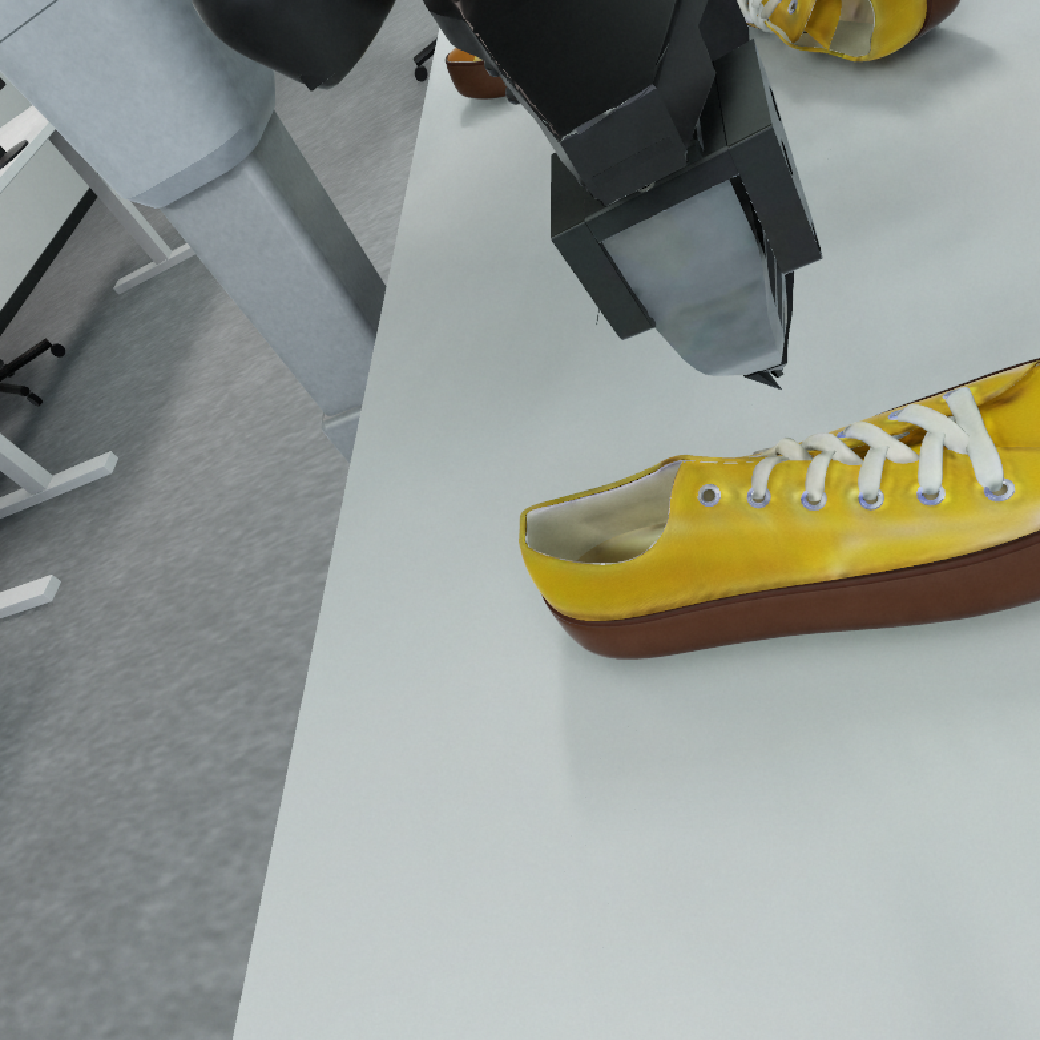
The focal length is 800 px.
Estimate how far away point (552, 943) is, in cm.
28.2
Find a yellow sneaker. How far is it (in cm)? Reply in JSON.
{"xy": [881, 545], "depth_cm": 27.0}
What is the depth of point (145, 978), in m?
1.301
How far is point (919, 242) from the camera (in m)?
0.401
